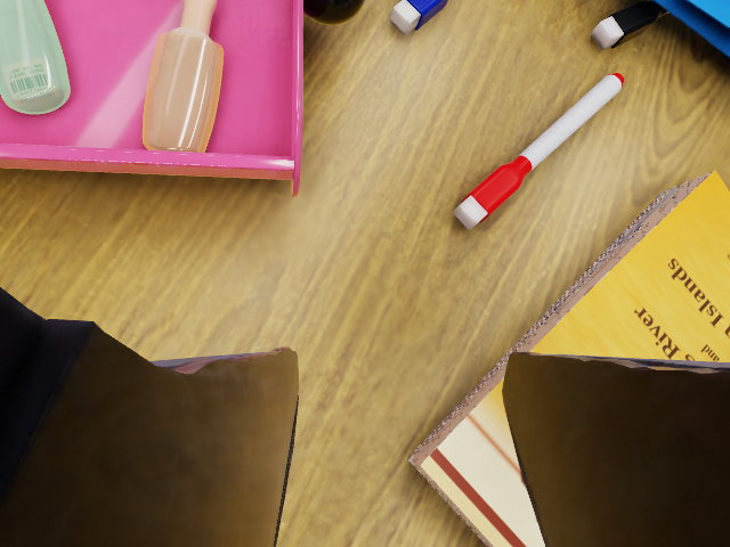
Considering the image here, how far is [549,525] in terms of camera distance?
0.091m

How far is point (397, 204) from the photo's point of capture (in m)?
0.260

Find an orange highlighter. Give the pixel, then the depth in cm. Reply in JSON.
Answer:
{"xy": [186, 89], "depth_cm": 22.3}

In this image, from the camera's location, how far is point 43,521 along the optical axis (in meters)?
0.027

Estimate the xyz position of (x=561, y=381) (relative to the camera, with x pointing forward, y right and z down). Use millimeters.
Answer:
(83, 28, 15)

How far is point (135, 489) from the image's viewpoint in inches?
1.47

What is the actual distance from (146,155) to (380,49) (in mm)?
129

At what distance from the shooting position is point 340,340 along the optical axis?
0.795 feet

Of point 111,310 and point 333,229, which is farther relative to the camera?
point 333,229

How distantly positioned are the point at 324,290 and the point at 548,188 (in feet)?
0.379

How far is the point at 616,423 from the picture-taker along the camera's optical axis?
0.219ft

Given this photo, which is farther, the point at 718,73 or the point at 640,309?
the point at 718,73

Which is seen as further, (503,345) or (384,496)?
(503,345)

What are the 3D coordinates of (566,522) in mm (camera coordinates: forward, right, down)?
(83, 29, 35)

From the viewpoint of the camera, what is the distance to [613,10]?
0.301m

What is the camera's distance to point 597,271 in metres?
0.250

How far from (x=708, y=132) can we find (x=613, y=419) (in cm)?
28.3

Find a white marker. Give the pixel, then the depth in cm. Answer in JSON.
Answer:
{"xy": [541, 147], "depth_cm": 26.4}

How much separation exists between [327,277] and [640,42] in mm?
204
